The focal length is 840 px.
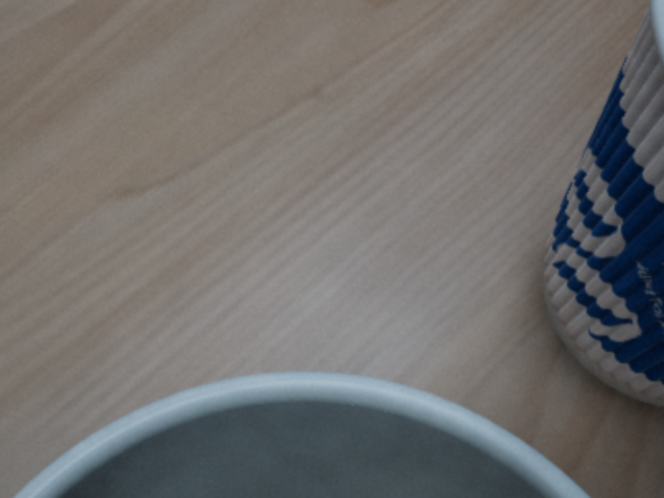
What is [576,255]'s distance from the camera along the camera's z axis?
0.556ft

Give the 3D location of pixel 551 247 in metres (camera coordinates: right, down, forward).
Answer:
(0.049, 0.000, 0.188)

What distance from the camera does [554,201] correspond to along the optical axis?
0.697ft

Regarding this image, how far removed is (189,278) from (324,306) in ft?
0.11

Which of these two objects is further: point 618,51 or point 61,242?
point 618,51

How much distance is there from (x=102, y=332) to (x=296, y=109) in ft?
0.25

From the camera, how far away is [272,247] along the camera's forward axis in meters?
0.20

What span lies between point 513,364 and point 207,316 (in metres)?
0.07

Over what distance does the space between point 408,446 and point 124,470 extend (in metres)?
0.03

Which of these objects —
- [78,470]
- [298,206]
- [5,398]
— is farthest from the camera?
[298,206]

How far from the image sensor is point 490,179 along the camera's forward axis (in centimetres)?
21.4

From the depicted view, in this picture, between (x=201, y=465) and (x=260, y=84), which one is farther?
(x=260, y=84)

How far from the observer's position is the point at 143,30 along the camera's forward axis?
0.23 metres

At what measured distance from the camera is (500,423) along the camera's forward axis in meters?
0.19

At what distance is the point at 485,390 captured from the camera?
7.45 inches

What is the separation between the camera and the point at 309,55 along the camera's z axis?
22.8 centimetres

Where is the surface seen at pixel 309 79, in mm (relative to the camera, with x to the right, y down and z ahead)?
(-6, -45, 224)

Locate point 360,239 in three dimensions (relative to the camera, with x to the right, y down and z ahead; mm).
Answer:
(7, -2, 204)

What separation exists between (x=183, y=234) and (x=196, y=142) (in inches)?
1.04

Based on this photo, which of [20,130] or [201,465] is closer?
[201,465]

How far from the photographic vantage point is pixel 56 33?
8.90 inches

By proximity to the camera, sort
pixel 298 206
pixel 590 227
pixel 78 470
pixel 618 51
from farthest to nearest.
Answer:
1. pixel 618 51
2. pixel 298 206
3. pixel 590 227
4. pixel 78 470
